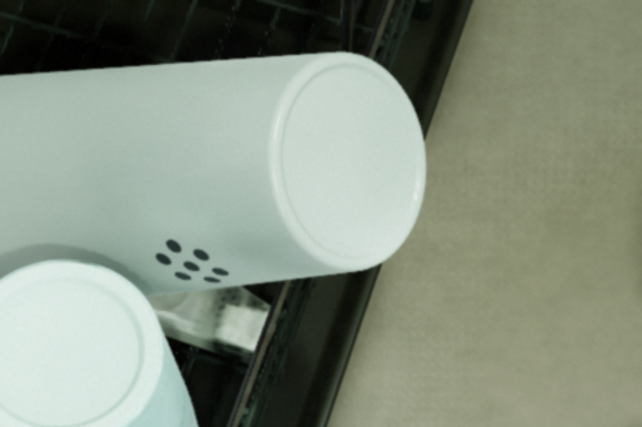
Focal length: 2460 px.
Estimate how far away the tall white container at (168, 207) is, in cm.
81.6
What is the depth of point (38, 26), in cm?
99.3
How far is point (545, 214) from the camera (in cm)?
97.2
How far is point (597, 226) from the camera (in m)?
0.969
